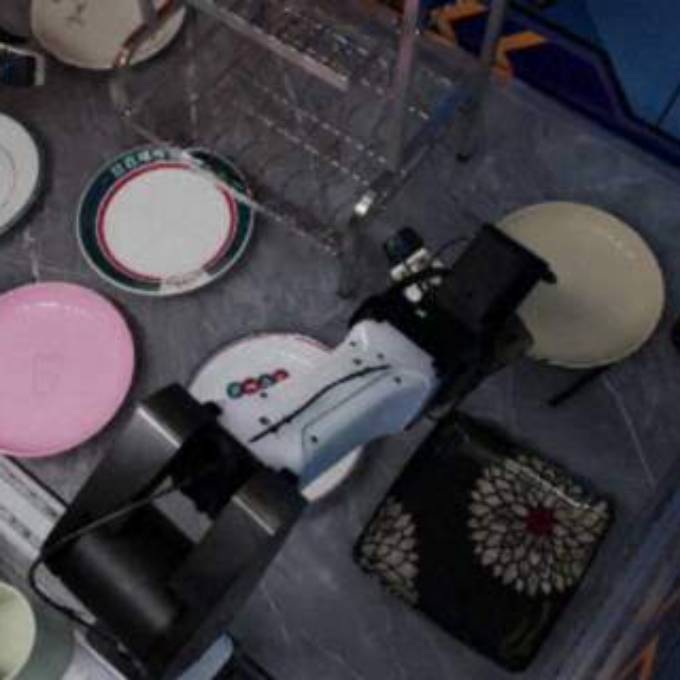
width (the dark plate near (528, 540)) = 19 centimeters
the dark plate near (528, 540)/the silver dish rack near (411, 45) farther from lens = the dark plate
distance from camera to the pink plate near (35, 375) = 91 centimeters
